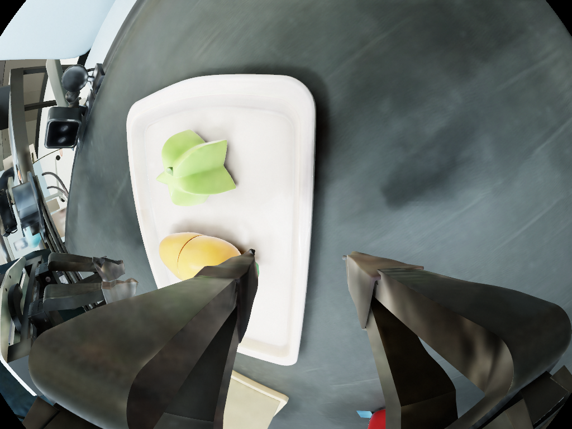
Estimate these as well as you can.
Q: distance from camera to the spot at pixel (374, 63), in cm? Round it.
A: 9
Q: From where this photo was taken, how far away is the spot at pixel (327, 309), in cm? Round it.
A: 15
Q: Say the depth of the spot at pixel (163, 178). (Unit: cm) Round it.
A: 12
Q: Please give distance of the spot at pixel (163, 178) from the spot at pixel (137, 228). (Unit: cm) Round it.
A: 12
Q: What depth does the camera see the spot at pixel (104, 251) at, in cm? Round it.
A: 26
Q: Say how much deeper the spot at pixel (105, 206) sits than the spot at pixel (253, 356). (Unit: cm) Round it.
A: 3
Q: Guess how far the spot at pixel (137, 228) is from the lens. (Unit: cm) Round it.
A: 20
